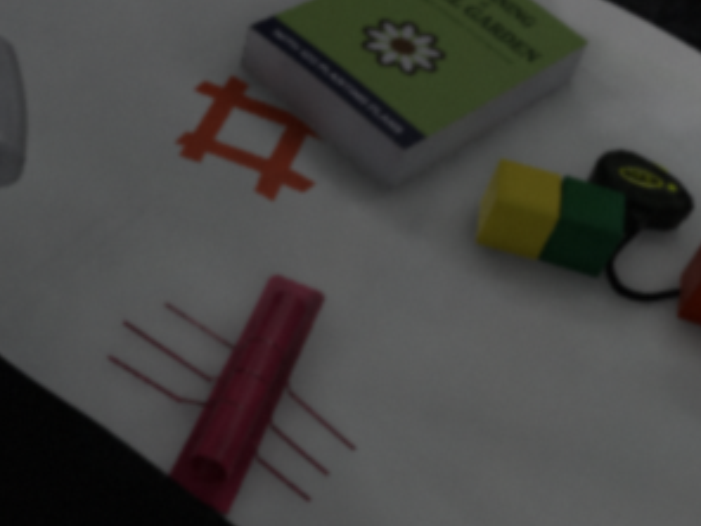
1. distance from camera to the magenta long holder @ column 271, row 356? Measure in cm.
78.2 cm
2. Give me the depth of the point at column 571, row 159. Measure in cm.
104.0 cm
3. Along the viewing direction, how far away is the yellow cube @ column 517, row 216? Measure in cm.
91.5 cm
